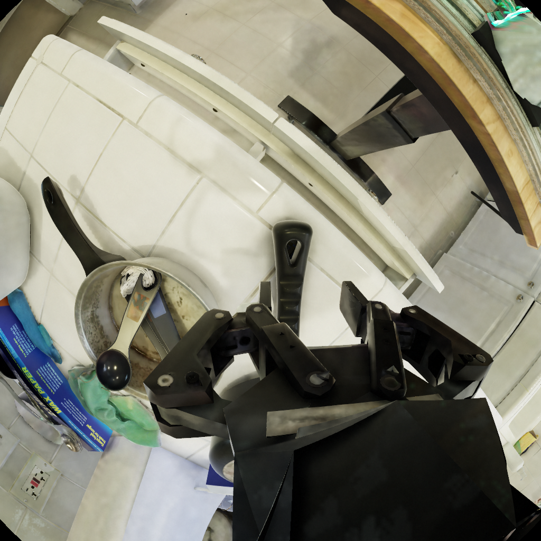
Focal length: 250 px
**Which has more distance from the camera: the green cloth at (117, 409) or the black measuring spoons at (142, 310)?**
I think the green cloth.

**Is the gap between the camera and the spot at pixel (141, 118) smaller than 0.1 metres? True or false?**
false

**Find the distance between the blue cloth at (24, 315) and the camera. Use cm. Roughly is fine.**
I'd say 25 centimetres.

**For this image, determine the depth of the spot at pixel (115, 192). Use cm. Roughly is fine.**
Somewhere near 22 centimetres.

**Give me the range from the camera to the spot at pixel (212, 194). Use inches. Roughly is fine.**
It's about 9 inches away.

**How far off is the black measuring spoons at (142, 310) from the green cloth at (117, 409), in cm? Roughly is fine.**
It comes to 23 centimetres.

